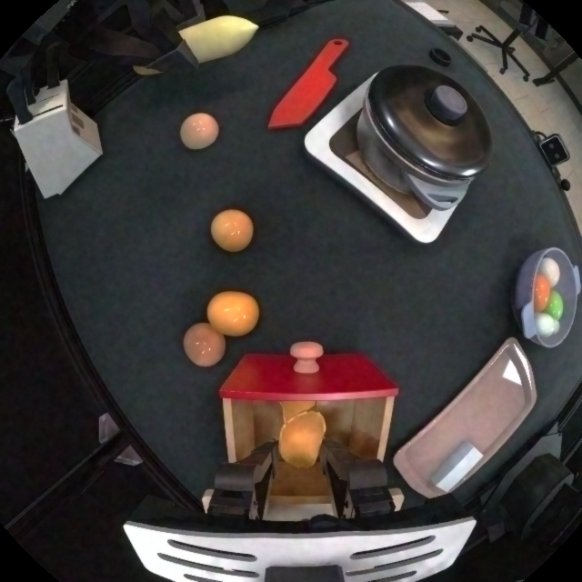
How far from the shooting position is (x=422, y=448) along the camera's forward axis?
24.1 cm

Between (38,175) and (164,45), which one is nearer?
(164,45)

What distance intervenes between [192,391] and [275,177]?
0.238 metres

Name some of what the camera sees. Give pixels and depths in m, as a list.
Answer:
- toy knife block [65,129]: 0.160 m
- white block [439,476]: 0.227 m
- red knife [312,92]: 0.228 m
- pink rectangular board [491,427]: 0.239 m
- black lid [450,149]: 0.136 m

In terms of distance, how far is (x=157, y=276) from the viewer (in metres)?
0.242

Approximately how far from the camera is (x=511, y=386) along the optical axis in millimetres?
238

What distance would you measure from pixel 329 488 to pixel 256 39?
49.6 centimetres

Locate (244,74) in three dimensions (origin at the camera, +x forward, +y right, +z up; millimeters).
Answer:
(235, -58, 270)

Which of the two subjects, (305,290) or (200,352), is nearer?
(200,352)

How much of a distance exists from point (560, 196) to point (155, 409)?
26.32 inches

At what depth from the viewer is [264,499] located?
0.119 metres

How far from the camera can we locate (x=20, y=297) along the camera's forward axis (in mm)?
189

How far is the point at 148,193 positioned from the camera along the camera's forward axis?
240mm

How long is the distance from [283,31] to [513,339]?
1.697 feet

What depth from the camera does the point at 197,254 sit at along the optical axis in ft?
0.791

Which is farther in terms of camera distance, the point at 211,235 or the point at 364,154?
the point at 211,235

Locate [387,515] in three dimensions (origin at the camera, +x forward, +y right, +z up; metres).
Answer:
(0.077, 0.043, -0.099)

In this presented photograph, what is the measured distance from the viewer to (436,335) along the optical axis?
0.788 ft
